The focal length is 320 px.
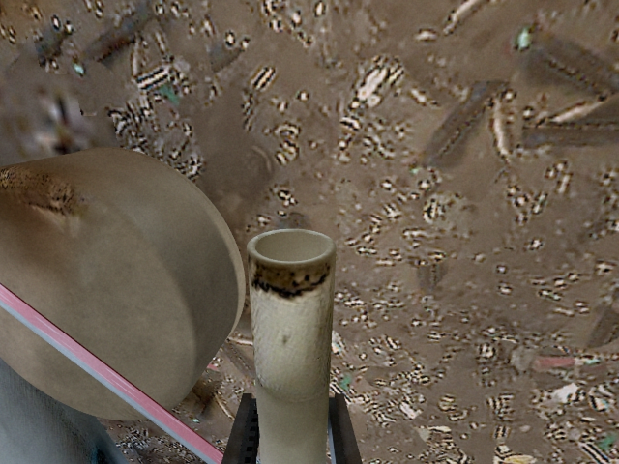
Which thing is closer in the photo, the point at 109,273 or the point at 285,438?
the point at 285,438

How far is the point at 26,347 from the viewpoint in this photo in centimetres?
20.0

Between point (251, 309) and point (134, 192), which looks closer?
point (251, 309)

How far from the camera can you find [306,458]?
0.375 feet

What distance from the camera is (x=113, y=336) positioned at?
0.18 metres

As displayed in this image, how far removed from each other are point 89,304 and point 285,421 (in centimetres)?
13.3

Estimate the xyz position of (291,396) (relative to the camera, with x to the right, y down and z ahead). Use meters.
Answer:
(-0.006, 0.052, 0.102)

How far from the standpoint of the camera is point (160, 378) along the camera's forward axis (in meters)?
0.19

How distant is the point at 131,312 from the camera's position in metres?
0.17

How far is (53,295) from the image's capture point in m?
0.17

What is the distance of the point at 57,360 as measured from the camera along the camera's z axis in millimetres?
197

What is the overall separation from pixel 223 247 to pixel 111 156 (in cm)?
9.0

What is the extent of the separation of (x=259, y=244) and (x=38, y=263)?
14.9 cm

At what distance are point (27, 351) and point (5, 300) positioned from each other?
4.2 cm

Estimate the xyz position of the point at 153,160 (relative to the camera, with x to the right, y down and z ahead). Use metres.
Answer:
(-0.105, -0.047, 0.209)

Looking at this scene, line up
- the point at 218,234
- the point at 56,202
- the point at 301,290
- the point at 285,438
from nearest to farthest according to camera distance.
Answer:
the point at 301,290 < the point at 285,438 < the point at 56,202 < the point at 218,234

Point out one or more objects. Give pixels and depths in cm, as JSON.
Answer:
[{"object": "thin cream pipe", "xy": [300, 393], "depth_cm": 10.2}]

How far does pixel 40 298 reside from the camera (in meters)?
0.18
